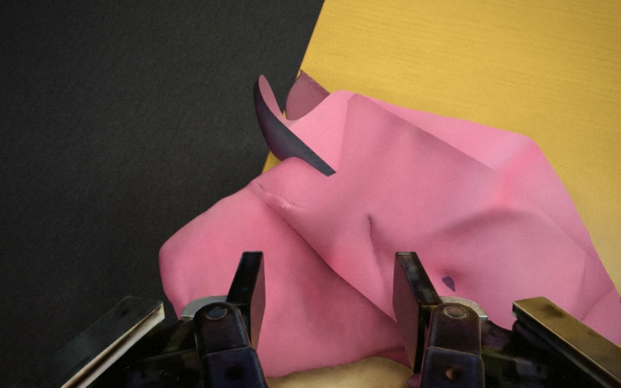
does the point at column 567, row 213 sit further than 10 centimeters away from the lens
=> Yes
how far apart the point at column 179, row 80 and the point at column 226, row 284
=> 111.6 centimeters
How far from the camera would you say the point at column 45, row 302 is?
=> 103.4 centimeters
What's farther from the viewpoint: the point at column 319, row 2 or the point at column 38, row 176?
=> The point at column 319, row 2
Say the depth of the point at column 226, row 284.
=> 26.6 centimeters
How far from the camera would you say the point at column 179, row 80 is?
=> 127.8 centimeters
